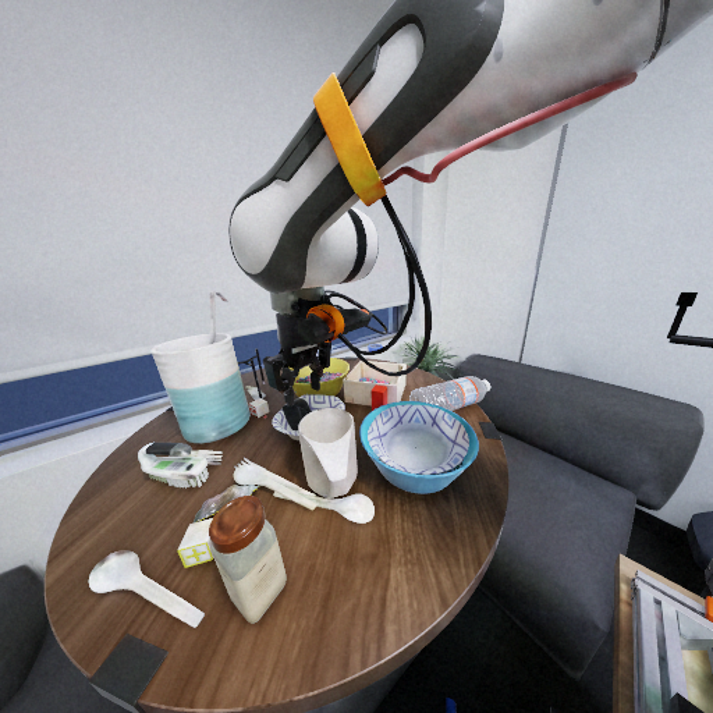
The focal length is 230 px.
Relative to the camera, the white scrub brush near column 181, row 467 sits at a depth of 0.372 m.
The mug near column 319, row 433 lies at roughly 0.381 m from the camera.
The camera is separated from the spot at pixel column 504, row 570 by 0.879 m.
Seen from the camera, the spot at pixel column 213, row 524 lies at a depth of 0.203 m.
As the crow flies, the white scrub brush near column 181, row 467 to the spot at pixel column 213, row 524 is 0.231 m.
